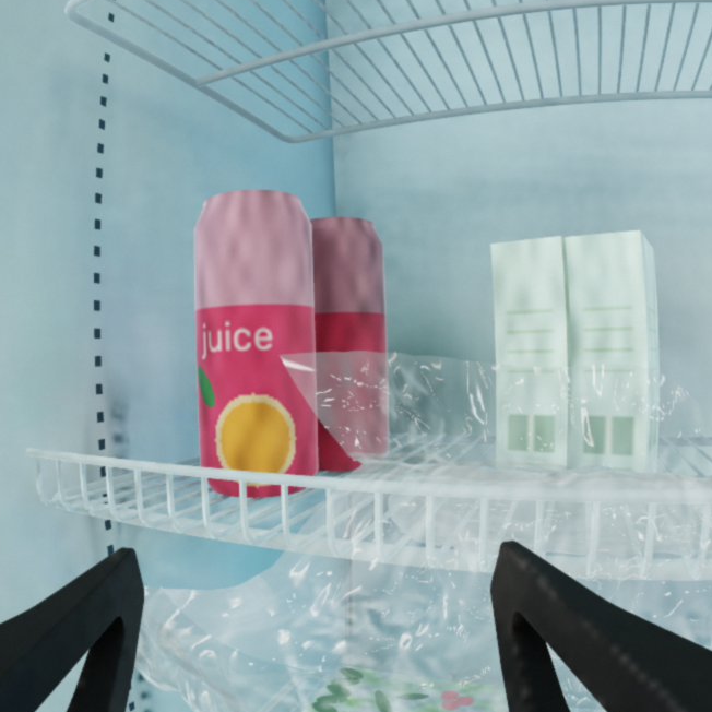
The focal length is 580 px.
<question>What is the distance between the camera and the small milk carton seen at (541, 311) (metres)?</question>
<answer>0.230</answer>
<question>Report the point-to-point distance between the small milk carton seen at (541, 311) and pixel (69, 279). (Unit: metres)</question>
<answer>0.234</answer>
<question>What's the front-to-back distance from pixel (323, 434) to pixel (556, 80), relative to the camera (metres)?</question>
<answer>0.238</answer>
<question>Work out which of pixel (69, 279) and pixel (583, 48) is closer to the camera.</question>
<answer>pixel (69, 279)</answer>
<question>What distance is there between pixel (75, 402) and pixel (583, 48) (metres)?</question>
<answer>0.567</answer>
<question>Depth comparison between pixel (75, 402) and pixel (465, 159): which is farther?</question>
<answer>pixel (465, 159)</answer>
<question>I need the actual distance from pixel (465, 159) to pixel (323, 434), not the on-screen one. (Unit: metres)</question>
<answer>0.388</answer>
